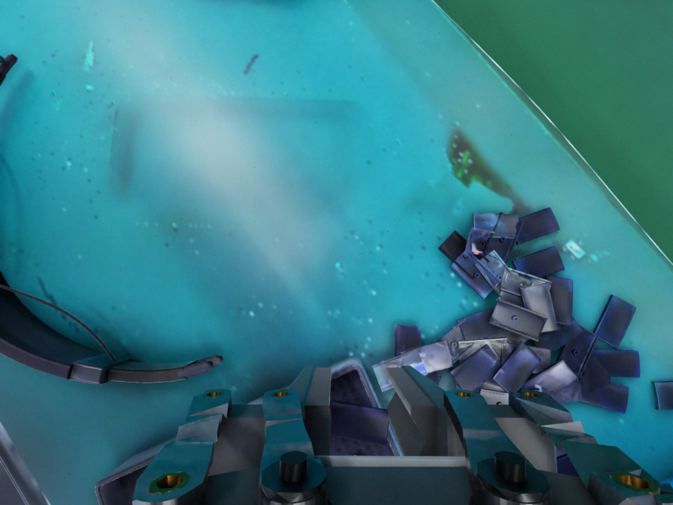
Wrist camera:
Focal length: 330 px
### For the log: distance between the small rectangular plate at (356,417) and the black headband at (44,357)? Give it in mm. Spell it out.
one hundred sixty-two millimetres

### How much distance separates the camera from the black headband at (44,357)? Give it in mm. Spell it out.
one hundred seventy-two millimetres

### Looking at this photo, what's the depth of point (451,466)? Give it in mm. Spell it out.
sixty-seven millimetres

